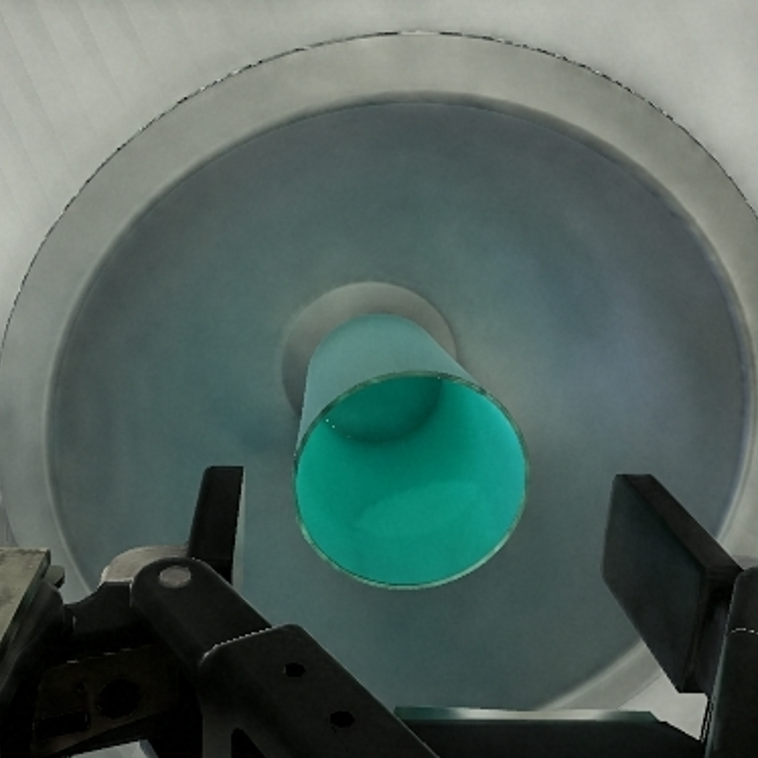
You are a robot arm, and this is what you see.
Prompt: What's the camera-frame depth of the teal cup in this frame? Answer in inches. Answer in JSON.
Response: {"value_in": 8.4}

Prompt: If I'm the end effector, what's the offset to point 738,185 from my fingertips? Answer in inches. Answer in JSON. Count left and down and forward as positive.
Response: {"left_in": -2.4, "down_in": -2.3, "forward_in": 0.6}

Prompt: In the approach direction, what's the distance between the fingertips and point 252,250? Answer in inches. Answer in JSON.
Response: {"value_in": 2.5}

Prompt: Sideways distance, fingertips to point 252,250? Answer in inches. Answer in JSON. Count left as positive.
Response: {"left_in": 1.3}

